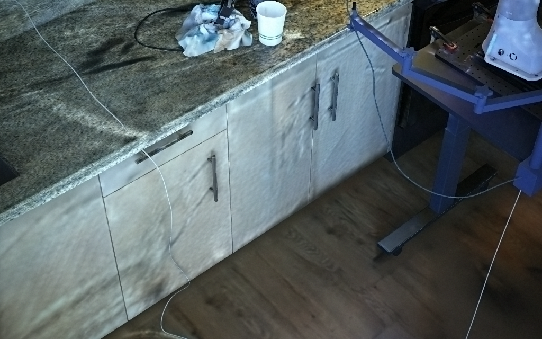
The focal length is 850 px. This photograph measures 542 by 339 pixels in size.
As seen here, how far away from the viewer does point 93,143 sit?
2.231 m

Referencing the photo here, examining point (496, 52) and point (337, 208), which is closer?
point (496, 52)

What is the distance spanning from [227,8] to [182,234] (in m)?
0.774

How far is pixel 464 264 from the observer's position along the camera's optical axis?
9.993 feet

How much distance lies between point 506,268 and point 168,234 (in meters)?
1.232

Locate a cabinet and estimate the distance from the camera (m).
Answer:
(276, 189), 2.907 m

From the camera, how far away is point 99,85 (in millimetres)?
2396

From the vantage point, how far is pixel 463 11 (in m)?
2.894

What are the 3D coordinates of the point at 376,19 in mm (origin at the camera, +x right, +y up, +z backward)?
(328, 467, -2660)

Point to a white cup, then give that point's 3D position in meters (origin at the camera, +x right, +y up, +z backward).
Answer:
(267, 33), at (-0.010, 0.397, -2.488)

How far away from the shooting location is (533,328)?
2860mm

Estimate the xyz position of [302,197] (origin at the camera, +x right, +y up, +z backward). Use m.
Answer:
(0.113, -0.100, -3.056)

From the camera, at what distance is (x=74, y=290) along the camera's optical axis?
2.480 m

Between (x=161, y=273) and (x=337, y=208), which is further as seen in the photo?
(x=337, y=208)

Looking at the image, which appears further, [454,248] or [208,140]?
[454,248]

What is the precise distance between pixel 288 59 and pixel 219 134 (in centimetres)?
30.0

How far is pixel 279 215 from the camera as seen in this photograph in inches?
119.02

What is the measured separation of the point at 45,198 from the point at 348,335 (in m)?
1.190

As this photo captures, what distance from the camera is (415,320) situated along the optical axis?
2.879 metres
